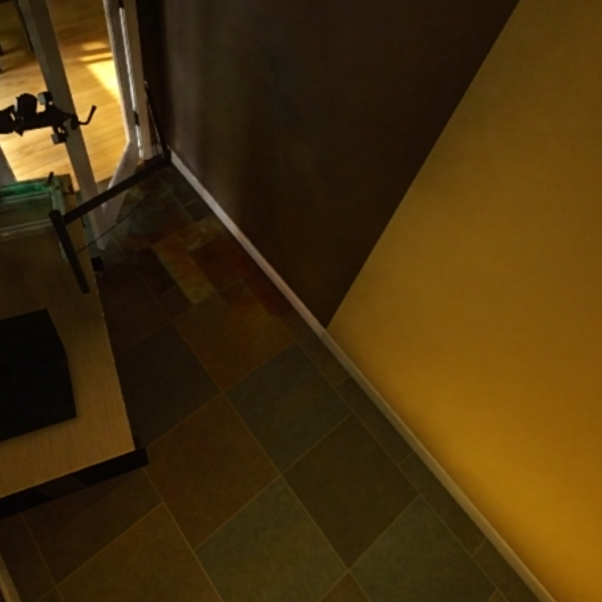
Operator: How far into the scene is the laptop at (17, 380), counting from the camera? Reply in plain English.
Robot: The photo places the laptop at (17, 380) at a depth of 1.51 m.
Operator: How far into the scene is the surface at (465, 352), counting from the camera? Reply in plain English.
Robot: The photo places the surface at (465, 352) at a depth of 1.76 m.
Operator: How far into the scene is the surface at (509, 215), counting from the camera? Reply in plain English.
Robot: The photo places the surface at (509, 215) at a depth of 1.29 m.
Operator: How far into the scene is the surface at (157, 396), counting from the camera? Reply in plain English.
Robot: The photo places the surface at (157, 396) at a depth of 2.32 m.
